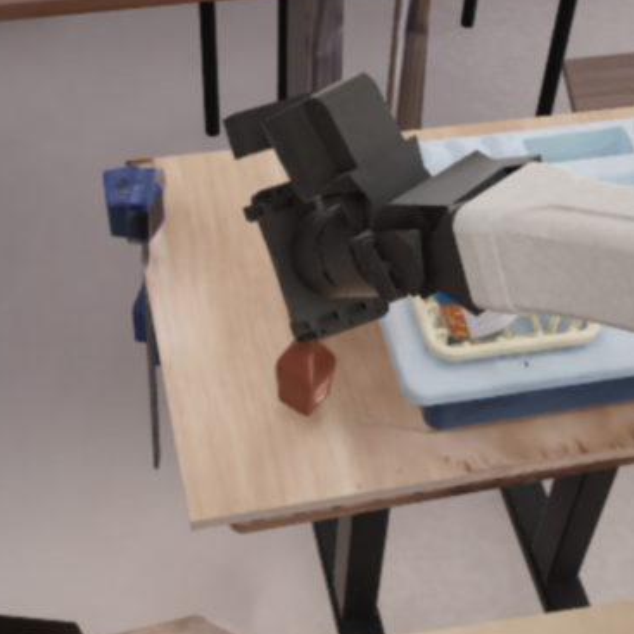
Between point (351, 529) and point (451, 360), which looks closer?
point (451, 360)

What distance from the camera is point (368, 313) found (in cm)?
76.7

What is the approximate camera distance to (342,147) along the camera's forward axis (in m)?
0.626

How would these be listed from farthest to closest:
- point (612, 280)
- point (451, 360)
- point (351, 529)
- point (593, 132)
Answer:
point (351, 529), point (593, 132), point (451, 360), point (612, 280)

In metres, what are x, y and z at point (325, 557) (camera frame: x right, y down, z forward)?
(0.012, 0.314, 1.563)

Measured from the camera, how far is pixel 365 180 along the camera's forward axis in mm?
624

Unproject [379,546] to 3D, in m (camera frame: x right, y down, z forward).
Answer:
(0.072, 0.265, 1.378)

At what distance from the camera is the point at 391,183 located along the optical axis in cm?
63.2

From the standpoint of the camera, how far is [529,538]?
62.60 inches

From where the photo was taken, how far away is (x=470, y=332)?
2.933ft

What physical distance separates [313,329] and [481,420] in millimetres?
214

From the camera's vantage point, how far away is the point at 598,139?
103.9 centimetres

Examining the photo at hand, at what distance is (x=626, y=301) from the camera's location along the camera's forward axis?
509 millimetres

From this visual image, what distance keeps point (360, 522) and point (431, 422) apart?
45.5 cm

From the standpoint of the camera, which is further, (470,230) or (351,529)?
(351,529)

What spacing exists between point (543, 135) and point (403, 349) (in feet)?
0.914

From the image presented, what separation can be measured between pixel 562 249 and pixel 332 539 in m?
1.109
